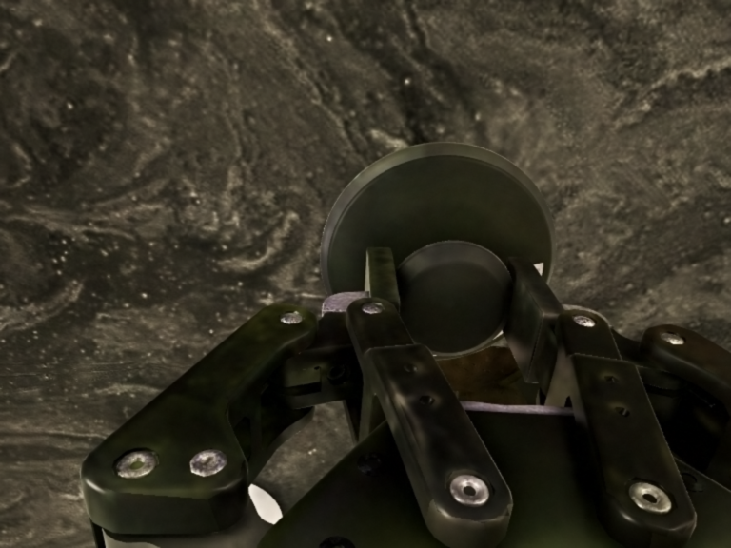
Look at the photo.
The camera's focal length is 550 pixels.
Q1. What's the camera's distance to pixel 244,428? Give it in millimetres.
A1. Around 105 mm.

Q2. In terms of distance to the camera, which is greater: pixel 491,24 or pixel 417,205?
A2. Pixel 491,24.

Q3. I'd like the distance from the camera to pixel 603,53. Give it in millimetres.
A3. Around 231 mm.

Q4. Along the viewing direction, how far away is pixel 701,79? Give it in millimetres.
A4. Around 236 mm.

Q5. Need depth of pixel 613,257 from the camera. Give it in millimetres.
A5. Around 272 mm.

Q6. How far from the camera would you say pixel 570,491 is? Give it in millimetres.
A6. Around 83 mm.

Q7. How distant is pixel 570,491 from pixel 491,24? Give it in millimetres.
A7. Around 199 mm.

